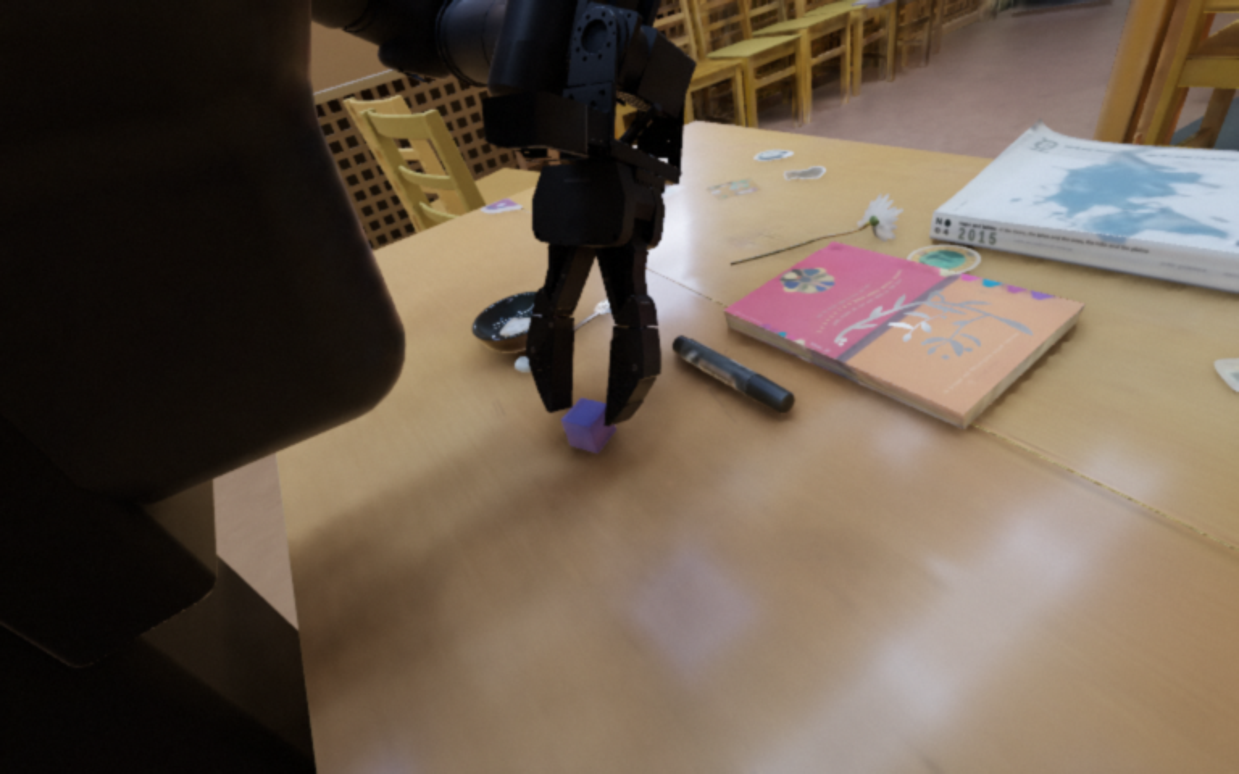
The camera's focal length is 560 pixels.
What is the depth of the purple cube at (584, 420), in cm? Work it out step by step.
Real size ≈ 3.9 cm
Edge pixels: (571, 409), (607, 441)
Apparent size = sqrt((607 - 571)^2 + (441 - 409)^2) = 48 px
Distance from the camera = focal length * real size / apparent size = 560 * 3.9 / 48 = 45.5 cm
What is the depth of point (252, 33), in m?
0.17
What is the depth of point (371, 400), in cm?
26.2
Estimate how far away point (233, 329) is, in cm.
21.3
